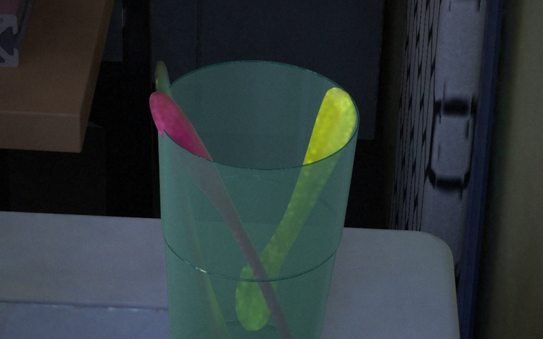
(1) Which is closer to where the photo was taken from, the point at <481, 330> or the point at <105, 277>?
Solution: The point at <105, 277>.
(2) What margin of depth does the point at <56, 160> have over the point at <119, 317>? No need to be exact.
Solution: 177 cm.
(3) What's the range from the camera to the point at <39, 191>? No need to be exact.
Solution: 281 cm.
(4) Say how far the point at <453, 188> is from the point at <119, 317>. No need to be exact.
Solution: 35 cm.
(5) What's the z-distance of the point at <453, 188> from the camera? No need to be exact.
Solution: 140 cm.
(6) Based on this photo, what's the distance between the point at <105, 277> and the point at <481, 330>? No need to be exact.
Solution: 45 cm.
